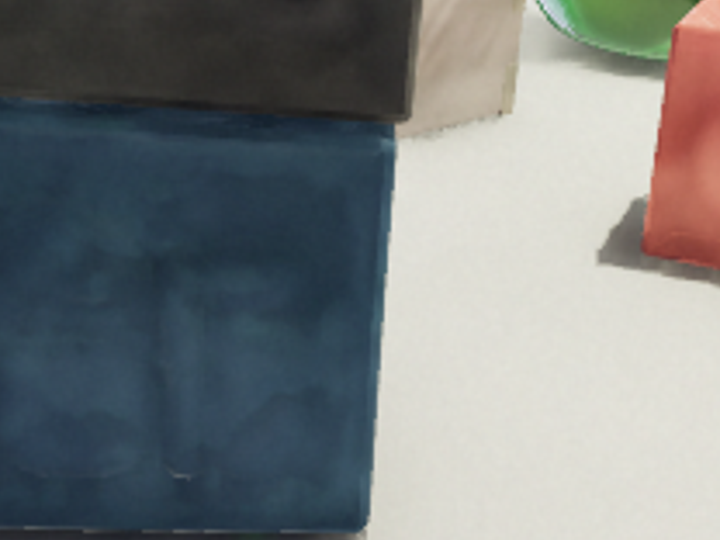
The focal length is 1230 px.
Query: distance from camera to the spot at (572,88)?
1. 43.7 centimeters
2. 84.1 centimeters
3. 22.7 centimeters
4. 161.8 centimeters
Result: 1
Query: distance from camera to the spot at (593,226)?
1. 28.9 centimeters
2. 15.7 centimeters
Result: 1
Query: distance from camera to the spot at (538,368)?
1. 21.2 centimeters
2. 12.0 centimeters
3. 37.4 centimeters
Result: 1
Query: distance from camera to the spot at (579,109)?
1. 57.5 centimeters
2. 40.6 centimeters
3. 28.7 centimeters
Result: 2
